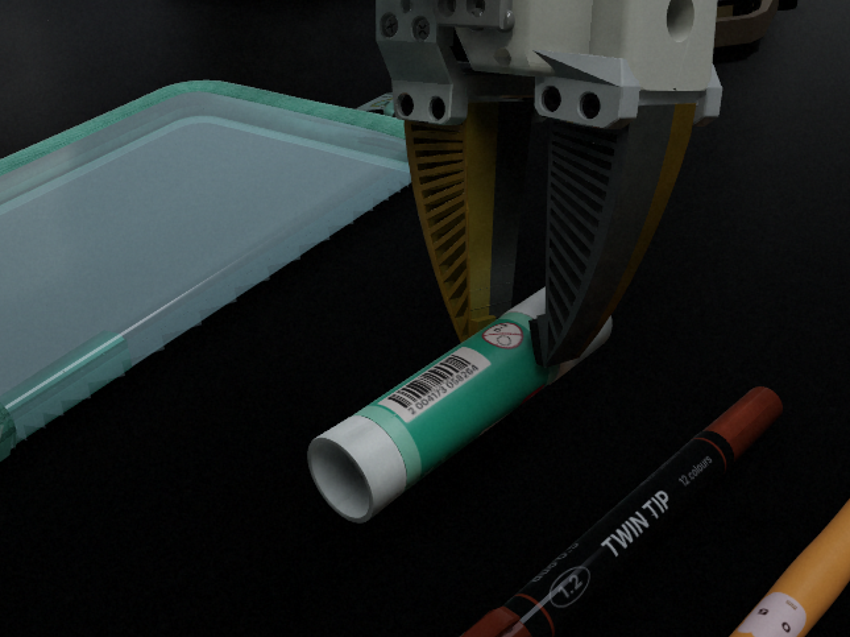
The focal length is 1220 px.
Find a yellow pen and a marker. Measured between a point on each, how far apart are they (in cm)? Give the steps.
Yellow pen: pixel (808, 576), depth ≈ 24.0 cm
Marker: pixel (588, 561), depth ≈ 24.6 cm
Offset across the image ≈ 4.2 cm
Depth offset = 24.6 − 24.0 = 0.6 cm
Distance = √(offset across the image² + depth offset²) = √(4.2² + 0.6²) = 4.2 cm
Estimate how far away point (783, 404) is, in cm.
30.9
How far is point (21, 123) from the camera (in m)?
0.511
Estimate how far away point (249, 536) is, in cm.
27.5
